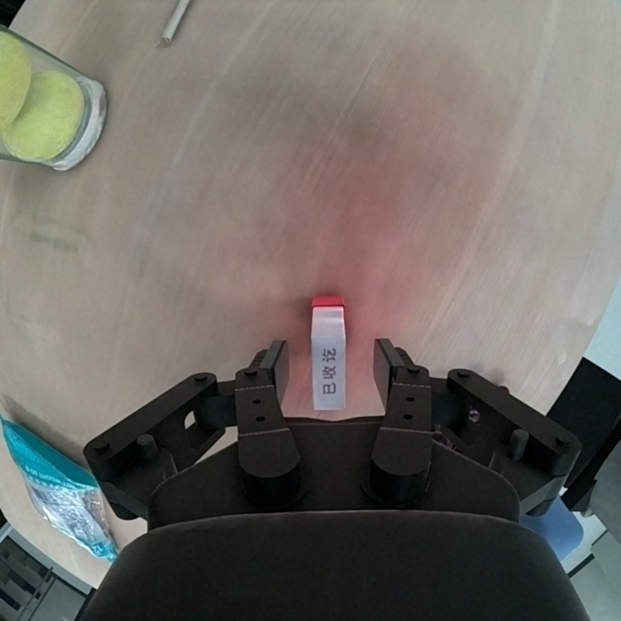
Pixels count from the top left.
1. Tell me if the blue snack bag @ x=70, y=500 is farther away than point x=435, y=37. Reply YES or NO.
YES
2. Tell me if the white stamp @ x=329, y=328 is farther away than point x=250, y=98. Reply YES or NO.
NO
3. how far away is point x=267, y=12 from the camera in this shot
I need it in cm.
around 13.0 centimetres
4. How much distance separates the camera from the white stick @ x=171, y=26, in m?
around 0.127 metres
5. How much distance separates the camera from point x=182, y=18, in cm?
around 13.0 centimetres
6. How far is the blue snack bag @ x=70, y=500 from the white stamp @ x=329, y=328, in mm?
around 358 millimetres
